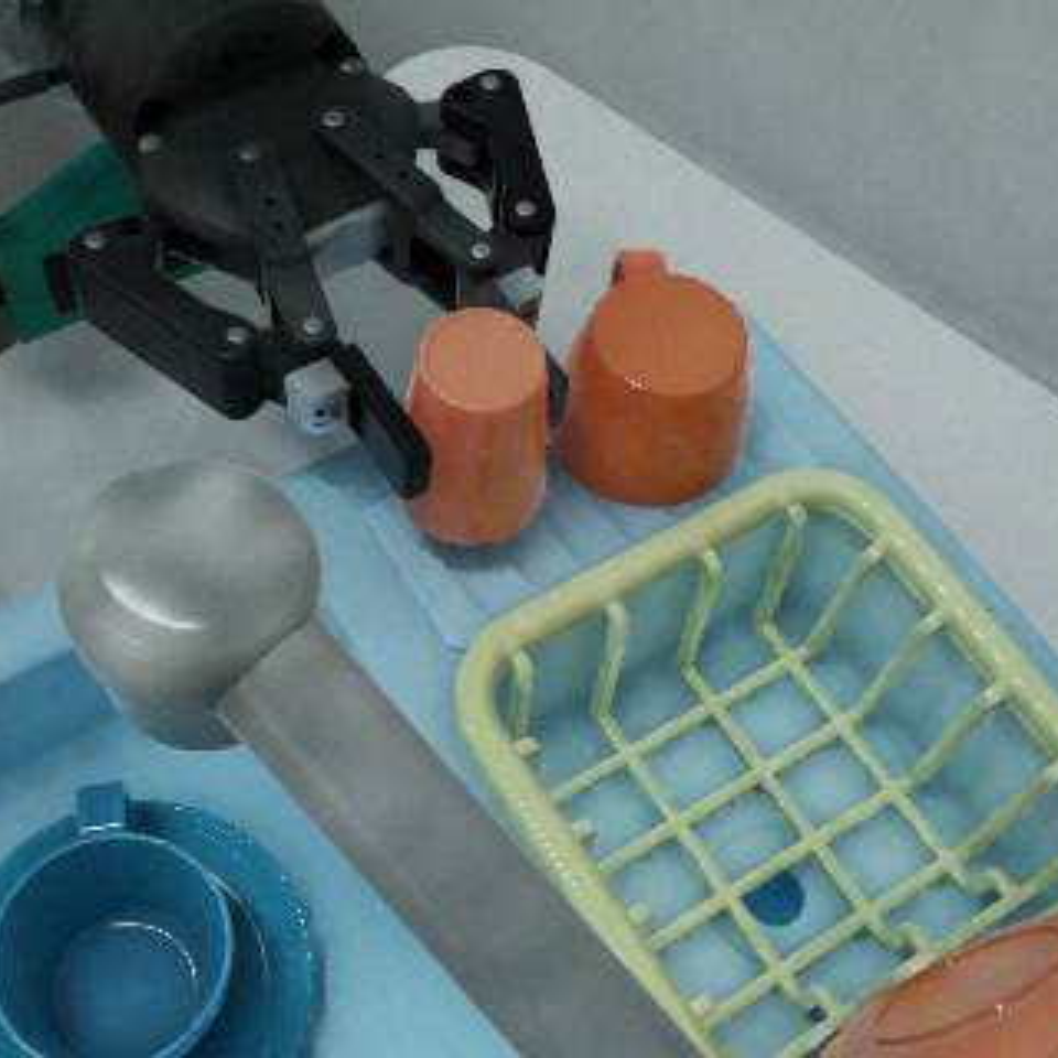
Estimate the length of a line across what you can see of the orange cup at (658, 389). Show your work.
True size: about 6.5 cm
Edges: (601, 498), (713, 288)
Apparent size = sqrt((713 - 601)^2 + (498 - 288)^2) = 238 px
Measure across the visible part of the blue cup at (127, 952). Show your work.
True size: about 5.9 cm
Edges: (20, 880), (217, 1012)
Apparent size = sqrt((217 - 20)^2 + (1012 - 880)^2) = 237 px
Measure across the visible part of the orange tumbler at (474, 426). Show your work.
True size: about 3.1 cm
Edges: (417, 426), (544, 426)
Apparent size = 544 - 417 = 127 px
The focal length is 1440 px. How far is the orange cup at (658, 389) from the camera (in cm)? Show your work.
Distance from the camera = focal length * true size / apparent size = 1440 * 6.5 / 238 = 39.3 cm
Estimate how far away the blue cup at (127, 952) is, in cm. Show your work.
Distance from the camera = focal length * true size / apparent size = 1440 * 5.9 / 237 = 35.8 cm
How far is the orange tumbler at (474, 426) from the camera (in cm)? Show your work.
Distance from the camera = focal length * true size / apparent size = 1440 * 3.1 / 127 = 35.1 cm
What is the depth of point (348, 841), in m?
0.171
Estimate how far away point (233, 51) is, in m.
0.383
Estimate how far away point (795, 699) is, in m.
0.443
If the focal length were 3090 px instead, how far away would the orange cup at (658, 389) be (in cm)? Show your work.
Distance from the camera = focal length * true size / apparent size = 3090 * 6.5 / 238 = 84.4 cm
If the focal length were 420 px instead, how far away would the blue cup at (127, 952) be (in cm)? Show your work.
Distance from the camera = focal length * true size / apparent size = 420 * 5.9 / 237 = 10.5 cm
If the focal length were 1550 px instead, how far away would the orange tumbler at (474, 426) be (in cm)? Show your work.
Distance from the camera = focal length * true size / apparent size = 1550 * 3.1 / 127 = 37.8 cm
